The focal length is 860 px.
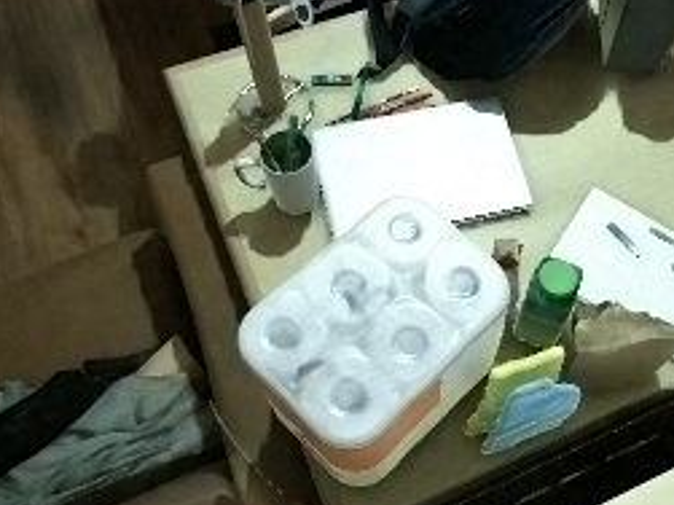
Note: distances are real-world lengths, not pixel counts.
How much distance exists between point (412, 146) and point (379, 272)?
0.45m

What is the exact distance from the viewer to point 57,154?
2483 millimetres

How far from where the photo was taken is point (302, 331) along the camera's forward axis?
3.595 ft

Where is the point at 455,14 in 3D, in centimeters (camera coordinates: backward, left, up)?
(-143.7, -20.3, 40.3)

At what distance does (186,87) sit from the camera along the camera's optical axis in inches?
63.64

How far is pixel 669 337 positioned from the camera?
3.678 ft

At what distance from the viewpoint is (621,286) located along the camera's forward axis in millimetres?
1385

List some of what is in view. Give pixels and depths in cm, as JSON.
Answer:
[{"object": "blue packet", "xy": [543, 398], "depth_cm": 113.7}, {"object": "brown cardboard tube", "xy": [272, 100], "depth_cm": 153.0}, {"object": "navy blue backpack", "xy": [506, 25], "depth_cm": 139.4}, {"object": "grey shirt", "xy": [154, 415], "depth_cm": 159.8}]

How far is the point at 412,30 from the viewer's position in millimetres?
1560

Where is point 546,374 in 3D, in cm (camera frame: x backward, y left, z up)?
(-117.0, -29.3, -17.1)

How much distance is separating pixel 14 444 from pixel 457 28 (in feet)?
3.30

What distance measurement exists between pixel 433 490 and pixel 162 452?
50.5cm

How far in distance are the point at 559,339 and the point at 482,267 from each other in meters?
0.33

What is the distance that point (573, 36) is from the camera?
5.282 feet

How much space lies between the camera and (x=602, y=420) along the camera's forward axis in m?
1.31
